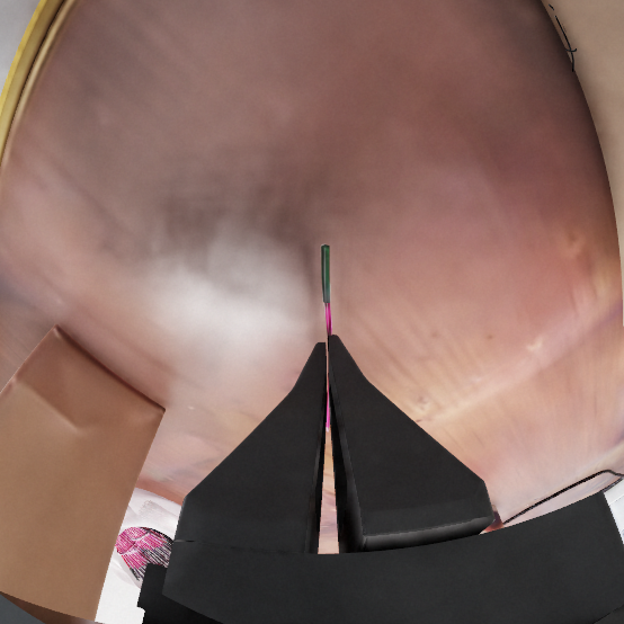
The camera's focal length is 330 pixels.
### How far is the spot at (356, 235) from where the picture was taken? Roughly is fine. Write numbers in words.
four inches

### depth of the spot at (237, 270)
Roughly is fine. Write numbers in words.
five inches

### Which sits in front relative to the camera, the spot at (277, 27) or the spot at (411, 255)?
the spot at (277, 27)

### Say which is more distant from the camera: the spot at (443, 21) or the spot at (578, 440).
the spot at (578, 440)

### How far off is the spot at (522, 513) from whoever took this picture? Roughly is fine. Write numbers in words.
twelve inches

